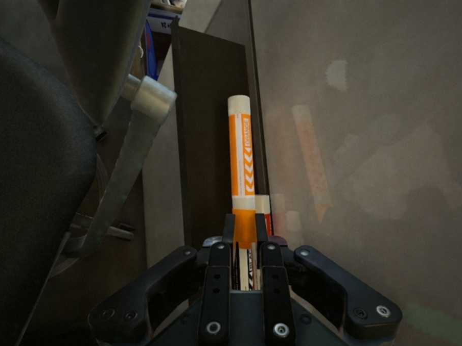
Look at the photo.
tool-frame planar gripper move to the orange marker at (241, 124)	3 millimeters to the left, 70 millimeters up.
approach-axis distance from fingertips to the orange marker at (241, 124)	40 millimeters.
